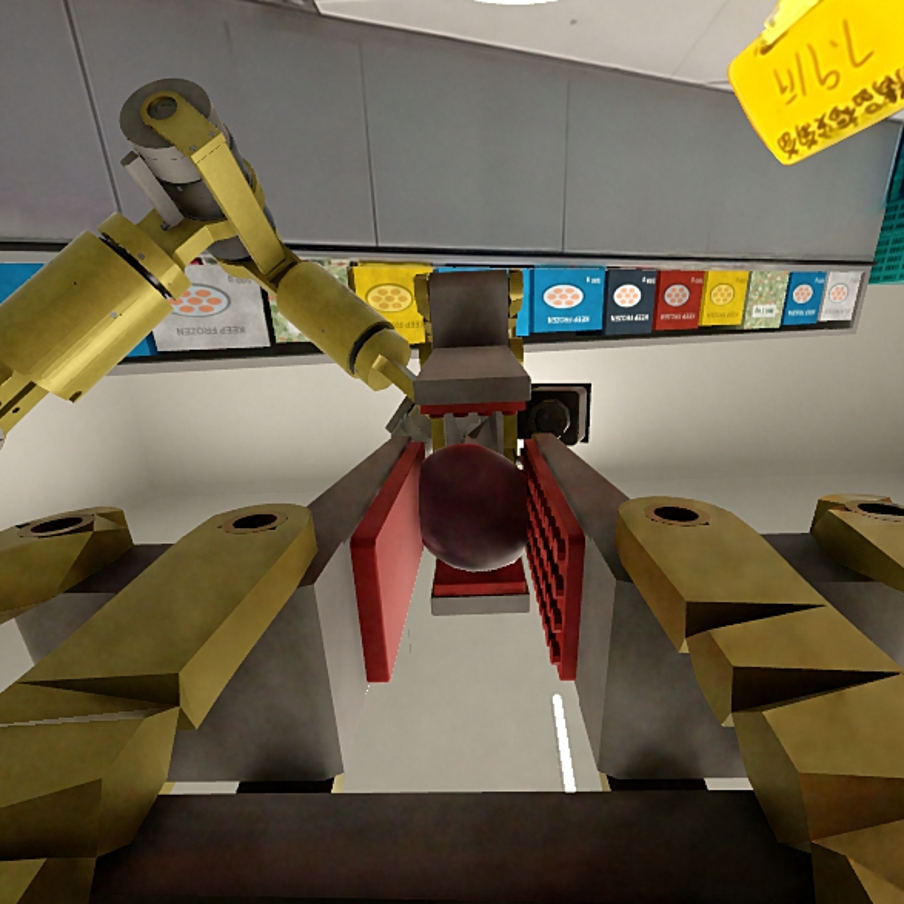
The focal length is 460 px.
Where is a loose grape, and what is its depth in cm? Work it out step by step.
Pixel: (479, 508)
Endpoints: (474, 443), (474, 570)
Size in pixels = 570 − 443 = 127 px
True size ≈ 2.6 cm
Distance from the camera = focal length × true size ÷ size in pixels = 460 × 2.6 ÷ 127 = 9.4 cm
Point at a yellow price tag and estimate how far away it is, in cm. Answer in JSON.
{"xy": [861, 31], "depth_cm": 46.4}
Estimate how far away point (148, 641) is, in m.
0.028
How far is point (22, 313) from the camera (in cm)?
37.1
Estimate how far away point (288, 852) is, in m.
0.021
